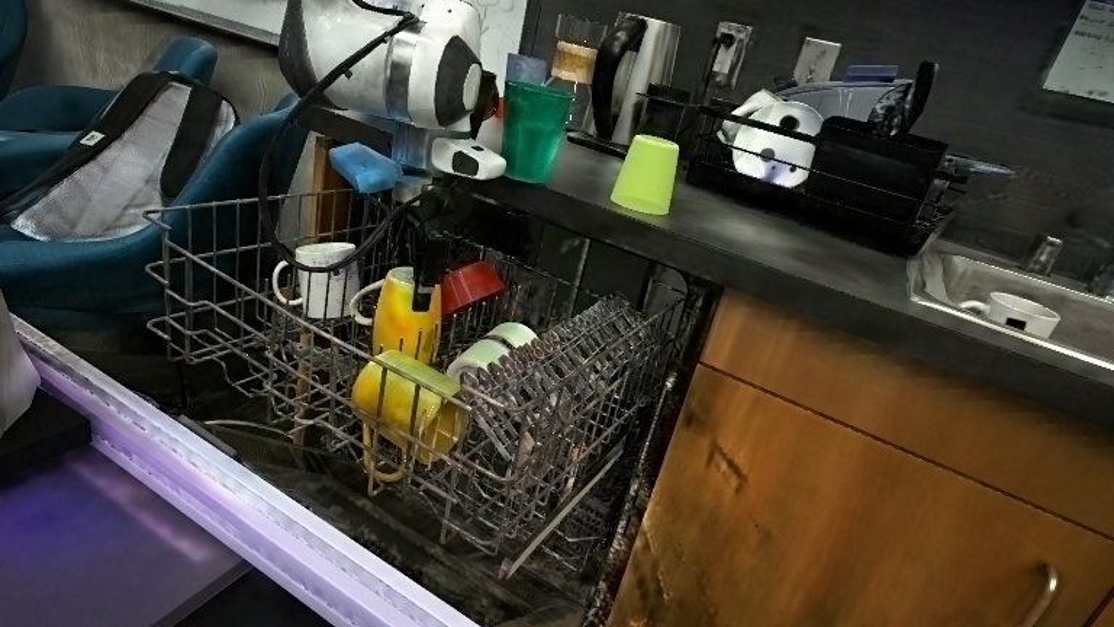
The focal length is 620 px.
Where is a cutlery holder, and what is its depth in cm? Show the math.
Position in the image: (850, 140)
Opposite edges: (821, 141), (927, 169)
Size in pixels = sqrt((927 - 821)^2 + (169 - 141)^2) = 110 px
Physical size: about 13.8 cm
Depth = focal length * physical size / size in pixels = 620 * 13.8 / 110 = 77.8 cm
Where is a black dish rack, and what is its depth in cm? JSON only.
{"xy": [810, 209], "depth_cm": 91.0}
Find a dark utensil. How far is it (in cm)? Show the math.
Position in the image: (924, 82)
Opposite edges: (899, 142), (931, 62)
Size in pixels = sqrt((931 - 899)^2 + (142 - 62)^2) = 86 px
Physical size: about 10.8 cm
Depth = focal length * physical size / size in pixels = 620 * 10.8 / 86 = 77.9 cm
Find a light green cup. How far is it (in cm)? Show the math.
Position in the image: (647, 179)
Opposite edges: (637, 211), (656, 136)
Size in pixels = sqrt((656 - 637)^2 + (211 - 136)^2) = 77 px
Physical size: about 9.5 cm
Depth = focal length * physical size / size in pixels = 620 * 9.5 / 77 = 76.5 cm
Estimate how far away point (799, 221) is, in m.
0.95
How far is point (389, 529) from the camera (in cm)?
97.1
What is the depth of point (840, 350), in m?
0.69
